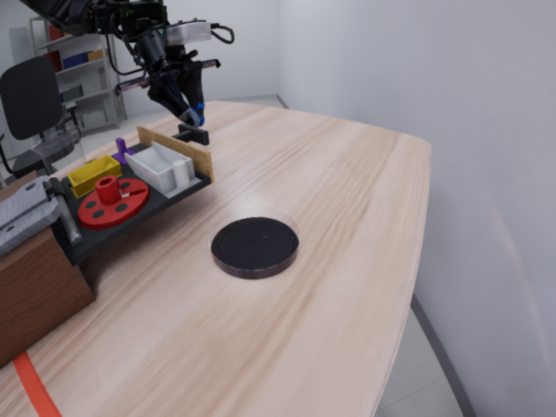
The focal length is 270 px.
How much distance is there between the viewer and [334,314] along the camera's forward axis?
19.3cm

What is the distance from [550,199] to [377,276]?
0.551 metres

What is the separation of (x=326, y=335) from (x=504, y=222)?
26.11 inches

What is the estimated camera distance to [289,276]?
8.83 inches

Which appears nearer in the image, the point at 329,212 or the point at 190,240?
the point at 190,240

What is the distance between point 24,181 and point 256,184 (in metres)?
0.297

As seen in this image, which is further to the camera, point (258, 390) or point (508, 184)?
point (508, 184)

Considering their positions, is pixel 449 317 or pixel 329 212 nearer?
pixel 329 212

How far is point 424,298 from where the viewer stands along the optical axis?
0.911 meters

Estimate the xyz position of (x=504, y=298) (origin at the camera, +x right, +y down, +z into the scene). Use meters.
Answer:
(0.618, 0.245, 0.521)

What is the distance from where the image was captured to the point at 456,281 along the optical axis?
0.732 meters

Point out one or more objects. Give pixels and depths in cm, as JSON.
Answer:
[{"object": "petri dish", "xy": [251, 252], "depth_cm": 24.5}, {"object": "flywheel", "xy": [110, 204], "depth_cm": 21.7}, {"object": "hopper", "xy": [84, 185], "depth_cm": 24.0}]

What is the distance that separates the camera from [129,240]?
0.257 m

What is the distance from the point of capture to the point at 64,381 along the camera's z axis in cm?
12.8

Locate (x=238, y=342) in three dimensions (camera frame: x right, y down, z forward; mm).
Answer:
(-28, 95, 175)

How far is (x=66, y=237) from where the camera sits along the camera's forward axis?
19.4cm

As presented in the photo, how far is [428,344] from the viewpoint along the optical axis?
84.5 cm

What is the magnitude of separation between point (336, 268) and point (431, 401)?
2.918 ft
